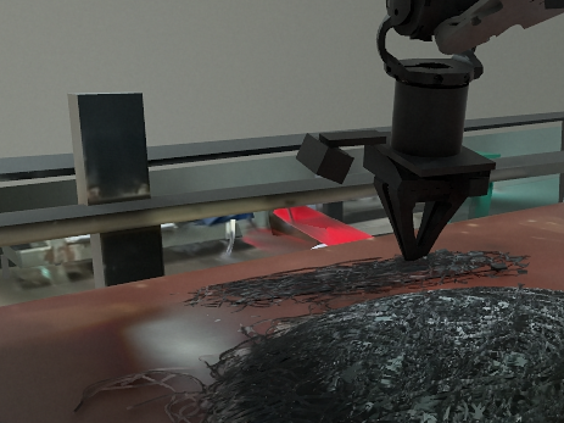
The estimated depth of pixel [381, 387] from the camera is 35.5 cm.
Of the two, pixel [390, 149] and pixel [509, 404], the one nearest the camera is pixel [509, 404].
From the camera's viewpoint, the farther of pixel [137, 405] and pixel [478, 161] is pixel [478, 161].
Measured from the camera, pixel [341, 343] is 40.6 cm away.
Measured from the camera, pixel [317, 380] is 38.4 cm away.
